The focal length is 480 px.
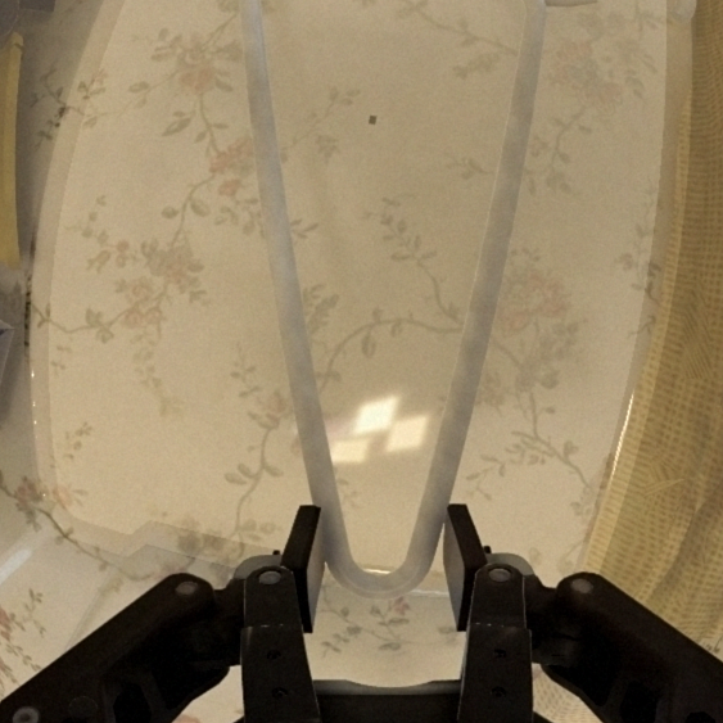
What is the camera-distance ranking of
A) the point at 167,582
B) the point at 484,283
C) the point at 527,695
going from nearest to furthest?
1. the point at 527,695
2. the point at 167,582
3. the point at 484,283

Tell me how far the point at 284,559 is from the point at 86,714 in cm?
6.3

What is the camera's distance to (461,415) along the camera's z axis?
13.6 cm

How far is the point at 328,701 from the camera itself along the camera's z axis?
0.066 meters

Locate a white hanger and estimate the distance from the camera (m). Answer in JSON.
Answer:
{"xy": [435, 493], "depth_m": 0.135}

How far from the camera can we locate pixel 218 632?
3.54 inches

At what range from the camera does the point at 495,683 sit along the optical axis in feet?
0.199

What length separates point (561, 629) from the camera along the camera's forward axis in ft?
0.284

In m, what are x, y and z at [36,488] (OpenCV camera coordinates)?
(-0.194, 0.071, 0.232)

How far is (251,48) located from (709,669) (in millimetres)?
217

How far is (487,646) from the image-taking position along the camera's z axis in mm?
70

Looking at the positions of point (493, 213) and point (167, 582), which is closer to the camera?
point (167, 582)

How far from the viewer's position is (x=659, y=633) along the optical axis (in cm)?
7.0

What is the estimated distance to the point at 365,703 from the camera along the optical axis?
0.214ft

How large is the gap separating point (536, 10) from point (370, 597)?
21.7 centimetres

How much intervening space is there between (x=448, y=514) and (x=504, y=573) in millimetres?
37

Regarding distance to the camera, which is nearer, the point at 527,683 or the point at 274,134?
the point at 527,683

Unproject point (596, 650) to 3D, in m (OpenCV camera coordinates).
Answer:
(0.056, 0.068, 0.090)
